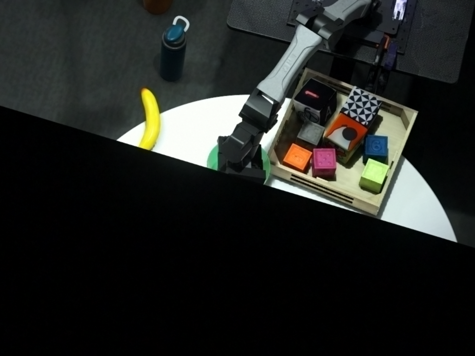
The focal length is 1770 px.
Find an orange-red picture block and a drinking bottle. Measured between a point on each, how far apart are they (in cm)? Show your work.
Orange-red picture block: pixel (350, 135), depth ≈ 429.5 cm
Drinking bottle: pixel (170, 55), depth ≈ 508.9 cm
Difference in the image plane ≈ 52.8 cm
Depth difference = 508.9 − 429.5 = 79.4 cm
Total distance = √(difference in the image plane² + depth difference²) = √(52.8² + 79.4²) = 95.4 cm
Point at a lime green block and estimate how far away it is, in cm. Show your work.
Position in the image: (373, 177)
Edge pixels: (368, 189), (379, 162)
Size in pixels = √((379 − 368)² + (189 − 162)²) = 29 px
Actual size ≈ 7.3 cm
Distance = focal length × actual size / size in pixels = 1770 × 7.3 / 29 = 445.6 cm
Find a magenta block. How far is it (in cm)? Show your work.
Position in the image: (324, 167)
Edge pixels: (323, 148), (323, 177)
Size in pixels = 177 − 148 = 29 px
Actual size ≈ 7.4 cm
Distance = focal length × actual size / size in pixels = 1770 × 7.4 / 29 = 451.7 cm
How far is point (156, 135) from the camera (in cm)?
432.1
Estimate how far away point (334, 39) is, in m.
4.108
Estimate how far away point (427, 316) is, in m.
2.452
